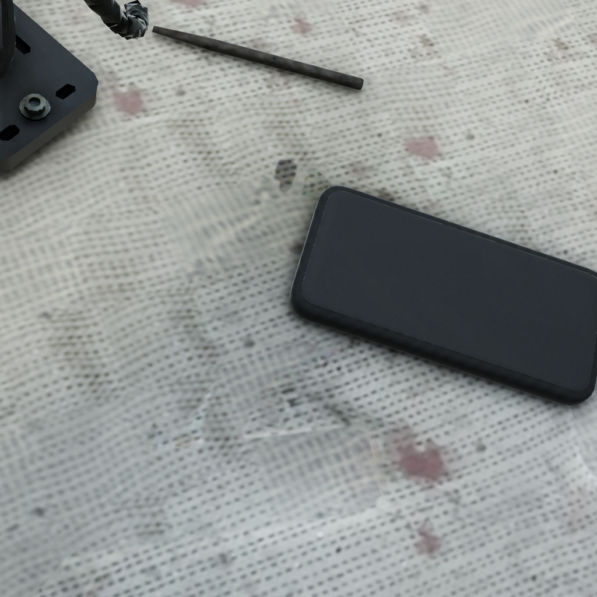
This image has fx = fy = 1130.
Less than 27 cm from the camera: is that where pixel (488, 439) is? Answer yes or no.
no

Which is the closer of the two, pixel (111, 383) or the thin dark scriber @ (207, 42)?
Going with pixel (111, 383).

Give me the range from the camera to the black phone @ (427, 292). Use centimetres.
53.3 cm or so.

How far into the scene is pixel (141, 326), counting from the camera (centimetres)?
Maybe 50.9 cm.

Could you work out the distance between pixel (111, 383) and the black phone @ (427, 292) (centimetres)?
About 15.2 cm.

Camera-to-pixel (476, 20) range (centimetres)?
That's 62.9 cm.

